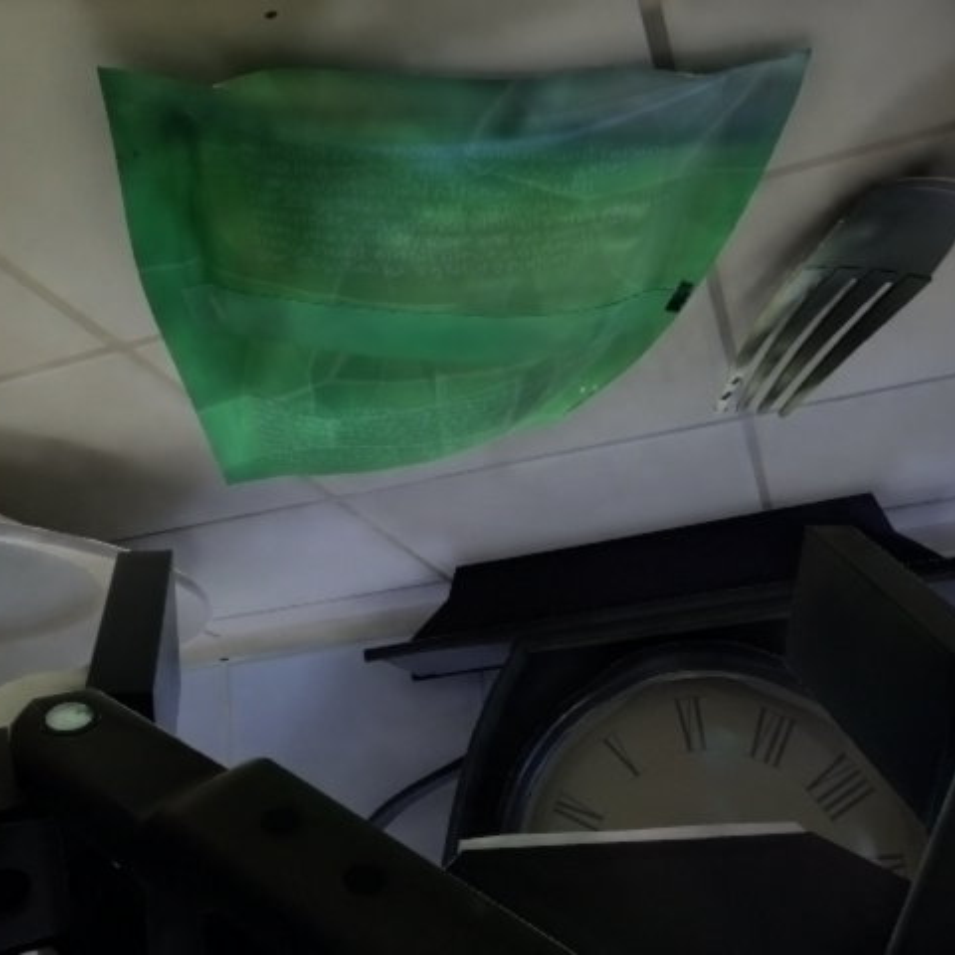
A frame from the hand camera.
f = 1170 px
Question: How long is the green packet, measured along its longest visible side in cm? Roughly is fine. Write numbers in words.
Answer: Nine centimetres

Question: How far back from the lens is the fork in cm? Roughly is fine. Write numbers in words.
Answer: Twenty centimetres

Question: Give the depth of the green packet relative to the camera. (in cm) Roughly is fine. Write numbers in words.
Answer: Sixteen centimetres

